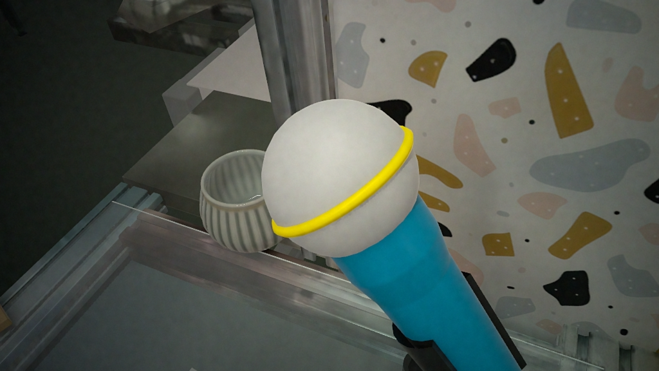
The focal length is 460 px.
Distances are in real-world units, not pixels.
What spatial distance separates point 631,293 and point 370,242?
292mm

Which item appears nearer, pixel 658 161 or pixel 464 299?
pixel 464 299

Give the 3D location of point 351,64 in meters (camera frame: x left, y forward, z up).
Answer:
(-0.014, 0.300, 0.078)

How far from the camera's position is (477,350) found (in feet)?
0.499

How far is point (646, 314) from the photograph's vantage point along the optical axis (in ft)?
1.109

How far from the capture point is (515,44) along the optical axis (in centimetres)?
25.0

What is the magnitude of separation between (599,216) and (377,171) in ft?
0.791

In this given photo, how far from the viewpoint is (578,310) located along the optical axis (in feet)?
1.194

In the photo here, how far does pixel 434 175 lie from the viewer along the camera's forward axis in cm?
33.4

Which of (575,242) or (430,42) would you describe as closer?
(430,42)

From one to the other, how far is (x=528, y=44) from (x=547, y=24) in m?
0.014

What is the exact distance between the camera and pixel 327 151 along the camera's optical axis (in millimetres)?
122

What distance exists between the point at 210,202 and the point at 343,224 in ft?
0.998

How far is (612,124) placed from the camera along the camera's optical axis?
0.843 ft

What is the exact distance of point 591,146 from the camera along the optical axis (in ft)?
0.888

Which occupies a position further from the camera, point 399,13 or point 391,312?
point 399,13

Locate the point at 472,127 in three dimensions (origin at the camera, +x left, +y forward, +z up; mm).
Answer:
(-91, 295, 37)
